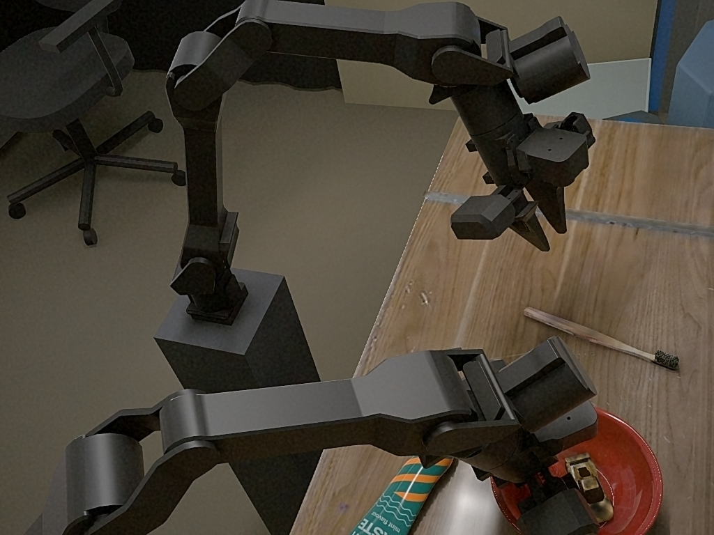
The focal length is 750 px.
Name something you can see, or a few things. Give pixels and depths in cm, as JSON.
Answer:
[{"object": "wooden toothbrush", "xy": [577, 331], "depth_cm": 91.6}]

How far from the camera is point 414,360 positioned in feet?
1.905

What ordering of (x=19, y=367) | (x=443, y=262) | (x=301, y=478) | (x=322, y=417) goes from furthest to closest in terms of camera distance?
(x=19, y=367) > (x=301, y=478) > (x=443, y=262) > (x=322, y=417)

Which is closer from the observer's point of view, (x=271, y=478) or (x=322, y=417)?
(x=322, y=417)

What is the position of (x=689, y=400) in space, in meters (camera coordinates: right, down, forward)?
(0.370, 0.148, 0.841)

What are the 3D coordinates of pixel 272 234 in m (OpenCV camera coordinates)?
(-0.268, -0.105, 2.401)

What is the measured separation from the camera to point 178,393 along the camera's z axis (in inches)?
20.99

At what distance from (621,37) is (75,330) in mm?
1864

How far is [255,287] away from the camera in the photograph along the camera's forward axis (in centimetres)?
106.3

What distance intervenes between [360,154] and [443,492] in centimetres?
189.4

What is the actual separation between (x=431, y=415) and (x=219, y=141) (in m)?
0.430

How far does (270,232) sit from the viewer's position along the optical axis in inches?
94.86

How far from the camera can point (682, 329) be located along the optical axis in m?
0.904

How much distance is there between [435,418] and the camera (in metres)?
0.547

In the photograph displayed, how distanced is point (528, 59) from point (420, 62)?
0.102m

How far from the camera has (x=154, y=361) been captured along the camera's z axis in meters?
2.130

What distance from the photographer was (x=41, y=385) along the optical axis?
7.009 feet

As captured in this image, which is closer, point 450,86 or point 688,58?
point 450,86
